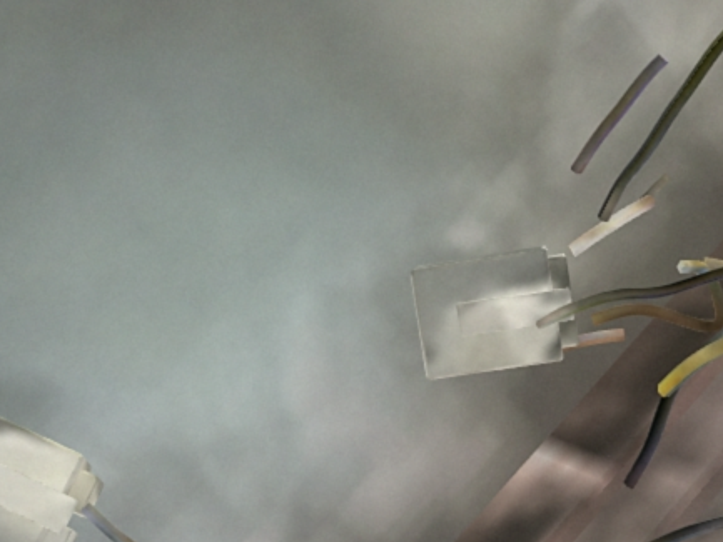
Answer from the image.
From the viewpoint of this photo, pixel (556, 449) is 360 mm away.
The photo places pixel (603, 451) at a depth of 344 mm.
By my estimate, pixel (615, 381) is 365 mm from the camera.
